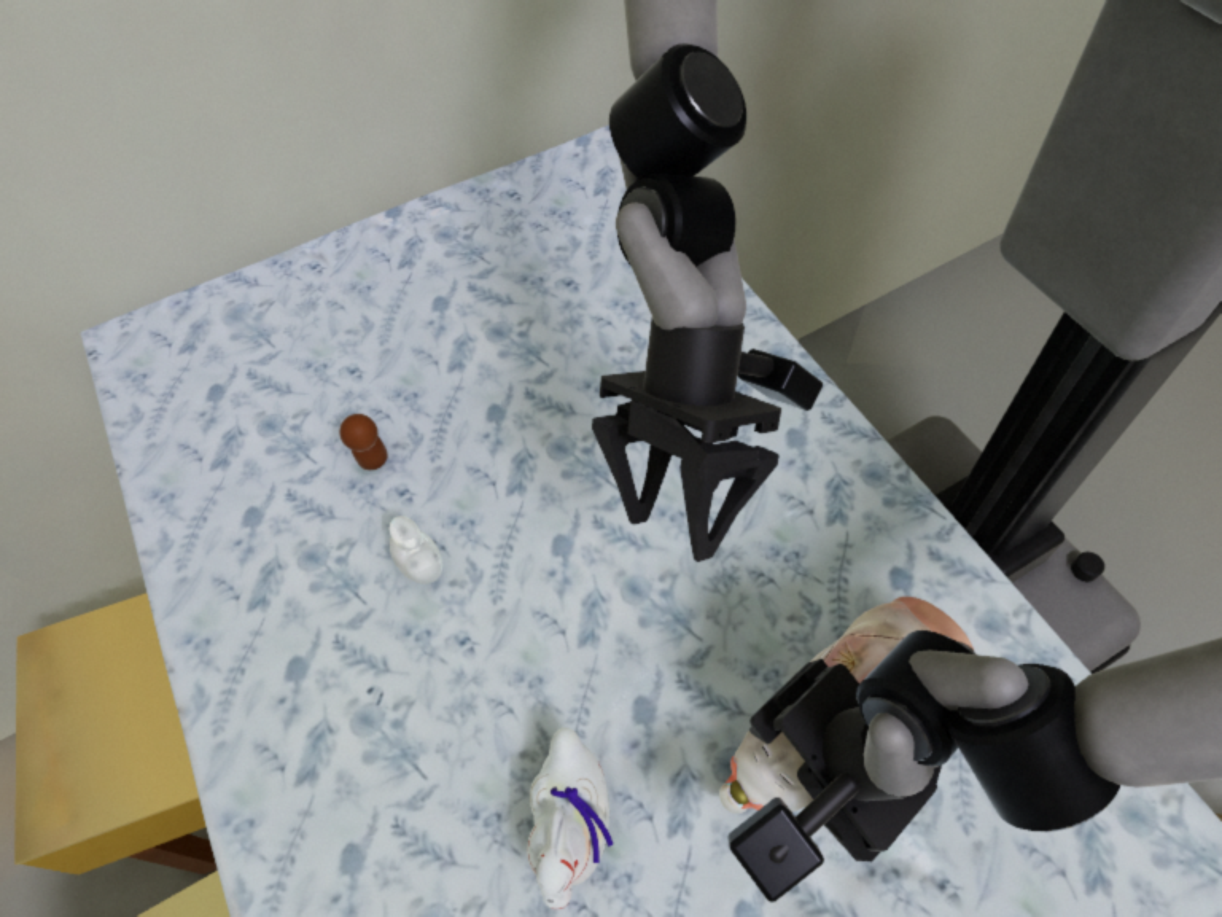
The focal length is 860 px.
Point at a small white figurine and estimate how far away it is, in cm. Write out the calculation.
Position in the image: (424, 556)
Edges: (389, 529), (438, 577)
Size in the image = sqrt((438 - 389)**2 + (577 - 529)**2) = 69 px
Real size ~ 6.3 cm
Distance = focal length * real size / size in the image = 860 * 6.3 / 69 = 78.5 cm
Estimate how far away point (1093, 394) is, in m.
0.925
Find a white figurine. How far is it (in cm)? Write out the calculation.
Position in the image: (576, 774)
Edges: (567, 905), (576, 734)
Size in the image = sqrt((576 - 567)**2 + (905 - 734)**2) = 171 px
Real size ~ 11.6 cm
Distance = focal length * real size / size in the image = 860 * 11.6 / 171 = 58.3 cm
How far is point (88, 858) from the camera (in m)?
1.055
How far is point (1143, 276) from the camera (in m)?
0.667
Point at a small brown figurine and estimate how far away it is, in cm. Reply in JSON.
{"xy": [354, 429], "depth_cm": 81.5}
